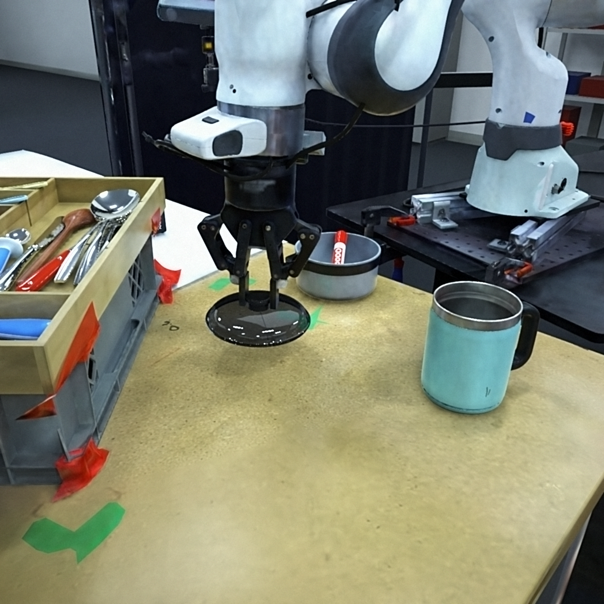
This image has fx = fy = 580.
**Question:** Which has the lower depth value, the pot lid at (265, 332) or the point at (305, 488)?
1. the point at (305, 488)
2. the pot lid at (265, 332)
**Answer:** 1

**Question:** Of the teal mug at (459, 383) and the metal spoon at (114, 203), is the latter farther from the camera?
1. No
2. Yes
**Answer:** 2

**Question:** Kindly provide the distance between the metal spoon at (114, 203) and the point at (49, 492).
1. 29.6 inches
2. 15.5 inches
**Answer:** 2

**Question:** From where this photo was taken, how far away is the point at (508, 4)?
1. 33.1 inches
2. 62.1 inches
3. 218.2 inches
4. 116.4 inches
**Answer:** 1

